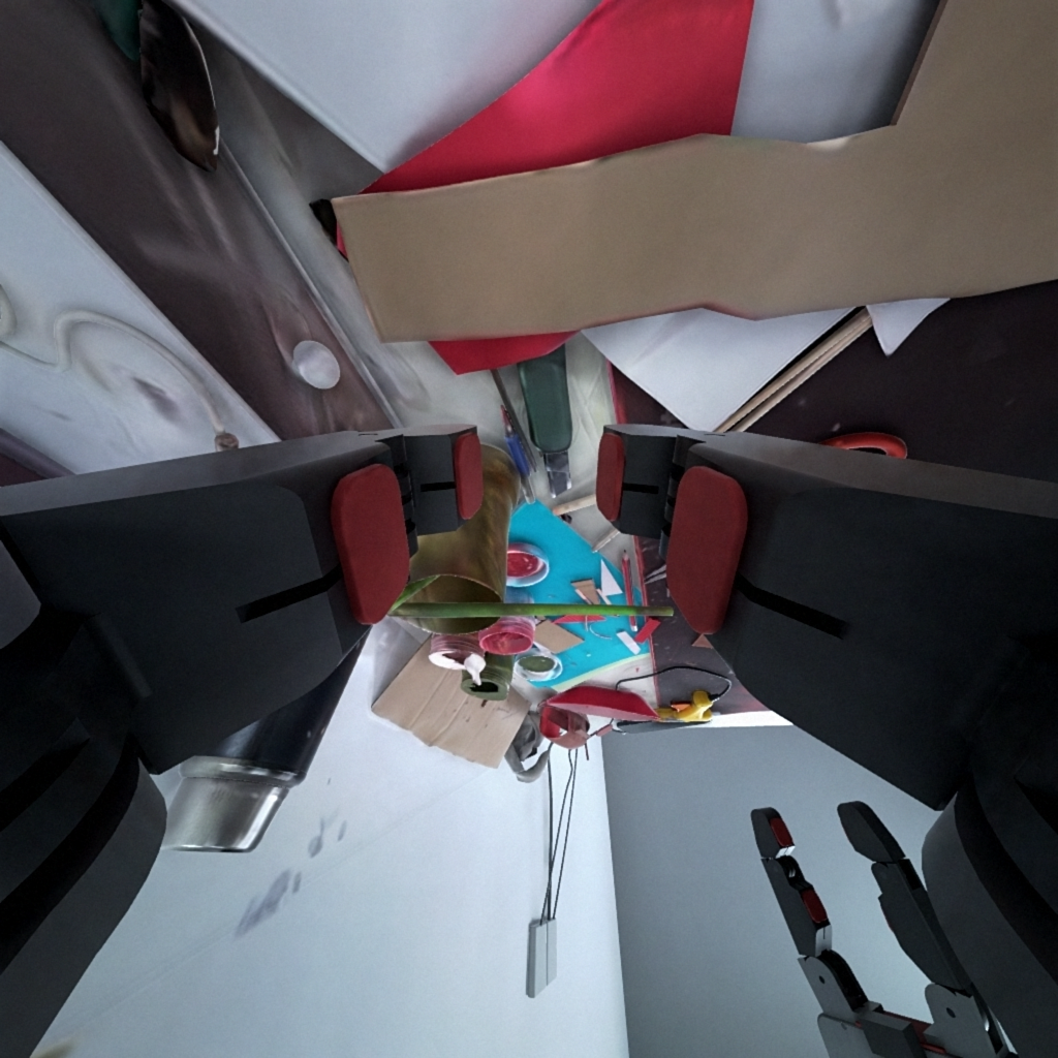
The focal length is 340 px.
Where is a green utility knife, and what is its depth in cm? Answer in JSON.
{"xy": [545, 413], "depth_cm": 20.8}
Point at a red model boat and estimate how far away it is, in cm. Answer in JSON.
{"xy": [565, 699], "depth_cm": 55.0}
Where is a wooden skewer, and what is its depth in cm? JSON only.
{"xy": [832, 339], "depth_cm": 17.4}
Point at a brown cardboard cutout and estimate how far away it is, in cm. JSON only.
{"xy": [465, 261], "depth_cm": 12.3}
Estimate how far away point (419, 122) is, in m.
0.10
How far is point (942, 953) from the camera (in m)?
0.34
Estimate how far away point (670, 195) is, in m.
0.11
